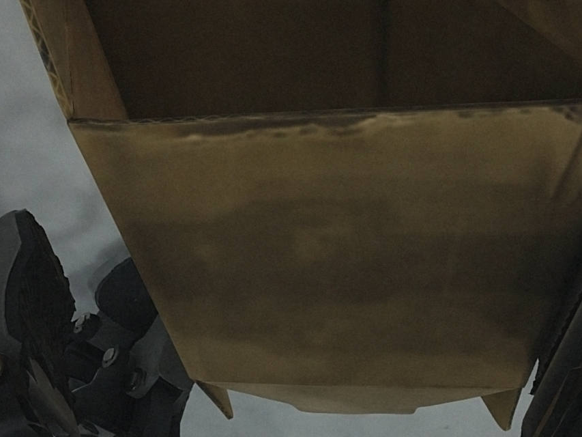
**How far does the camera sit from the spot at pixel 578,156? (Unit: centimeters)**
Close to 8.0 centimeters.

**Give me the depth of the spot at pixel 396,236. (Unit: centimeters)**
Maybe 9.5 centimeters.

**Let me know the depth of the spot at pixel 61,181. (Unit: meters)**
Looks like 0.201 meters.

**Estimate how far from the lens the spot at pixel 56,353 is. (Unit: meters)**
It's about 0.108 meters away.

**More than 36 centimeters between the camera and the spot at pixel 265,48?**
No.

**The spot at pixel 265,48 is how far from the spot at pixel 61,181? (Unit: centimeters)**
Just about 9.6 centimeters.

